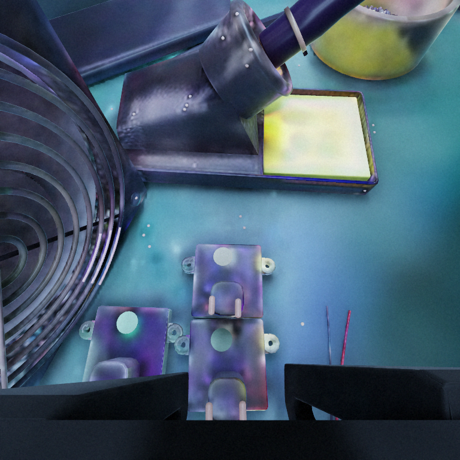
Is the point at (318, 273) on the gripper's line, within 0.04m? no
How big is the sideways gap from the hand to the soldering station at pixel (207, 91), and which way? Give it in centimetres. left 1.3cm
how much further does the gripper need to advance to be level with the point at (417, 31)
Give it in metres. 0.041m
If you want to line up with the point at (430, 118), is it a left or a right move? right
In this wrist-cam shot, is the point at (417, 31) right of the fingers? yes
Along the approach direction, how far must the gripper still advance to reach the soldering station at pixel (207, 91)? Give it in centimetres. 1.2cm
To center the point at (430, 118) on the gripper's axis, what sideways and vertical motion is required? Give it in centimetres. right 13.8cm, up 14.6cm
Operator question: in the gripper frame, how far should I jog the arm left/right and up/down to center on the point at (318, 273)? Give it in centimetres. right 4.5cm, up 4.1cm
